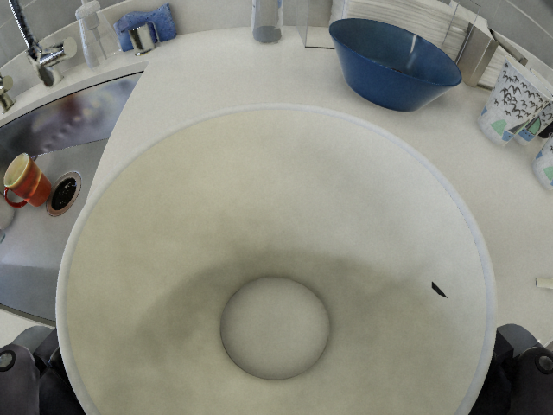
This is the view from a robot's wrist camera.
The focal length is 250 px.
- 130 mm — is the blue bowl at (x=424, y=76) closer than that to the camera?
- nope
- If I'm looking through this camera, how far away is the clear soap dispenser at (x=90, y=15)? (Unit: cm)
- 23.8 cm
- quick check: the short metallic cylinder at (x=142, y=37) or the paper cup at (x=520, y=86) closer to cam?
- the paper cup
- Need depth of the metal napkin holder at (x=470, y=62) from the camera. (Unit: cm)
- 29.4 cm
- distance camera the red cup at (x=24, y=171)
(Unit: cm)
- 30.6 cm
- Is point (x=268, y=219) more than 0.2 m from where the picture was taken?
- nope
